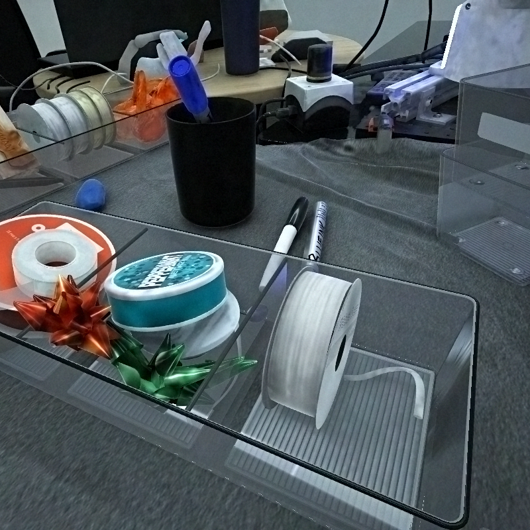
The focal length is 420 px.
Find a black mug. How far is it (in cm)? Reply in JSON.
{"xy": [216, 163], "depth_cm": 36.7}
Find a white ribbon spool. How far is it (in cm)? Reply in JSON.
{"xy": [325, 339], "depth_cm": 19.1}
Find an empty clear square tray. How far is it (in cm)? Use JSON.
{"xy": [526, 218], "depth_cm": 28.3}
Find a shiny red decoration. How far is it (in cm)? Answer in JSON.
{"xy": [70, 326], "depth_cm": 22.3}
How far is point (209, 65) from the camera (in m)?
1.080
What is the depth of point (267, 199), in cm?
45.8
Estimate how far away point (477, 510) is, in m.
0.194
